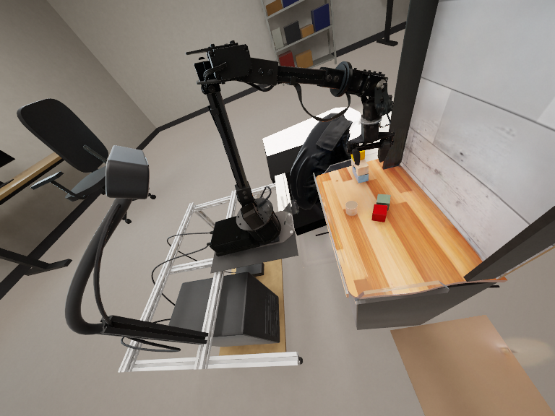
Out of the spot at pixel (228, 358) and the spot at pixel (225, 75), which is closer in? spot at pixel (225, 75)
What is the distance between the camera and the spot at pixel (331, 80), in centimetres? 28.6
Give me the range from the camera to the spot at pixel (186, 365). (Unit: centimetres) 38.7
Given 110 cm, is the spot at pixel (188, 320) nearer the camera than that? Yep
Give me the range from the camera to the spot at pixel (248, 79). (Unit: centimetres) 25.1
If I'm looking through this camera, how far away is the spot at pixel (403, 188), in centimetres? 46.7
